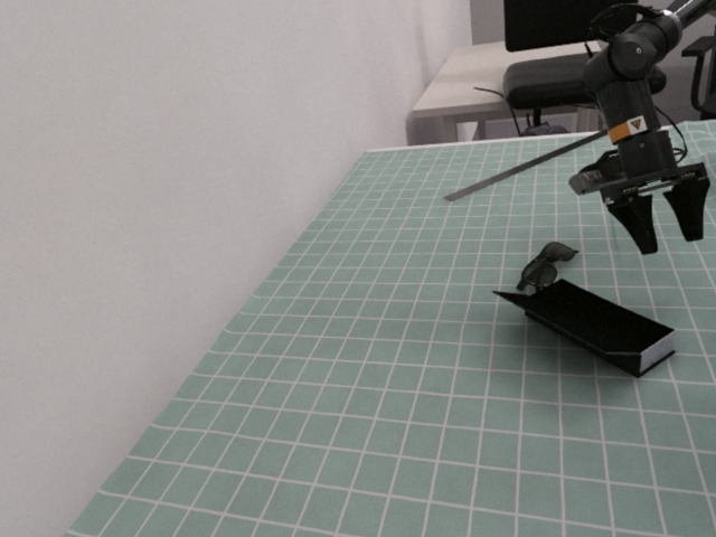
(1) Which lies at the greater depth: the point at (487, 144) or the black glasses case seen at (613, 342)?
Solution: The point at (487, 144) is the more distant one.
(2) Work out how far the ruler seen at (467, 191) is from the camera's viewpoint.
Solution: Its depth is about 111.1 cm.
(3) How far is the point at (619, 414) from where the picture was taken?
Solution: It's roughly 55.4 cm from the lens.
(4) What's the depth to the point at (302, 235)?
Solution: Roughly 106.7 cm from the viewpoint.
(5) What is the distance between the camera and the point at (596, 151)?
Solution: Looks like 118.6 cm.
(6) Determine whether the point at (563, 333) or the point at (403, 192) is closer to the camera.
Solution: The point at (563, 333) is the nearer one.
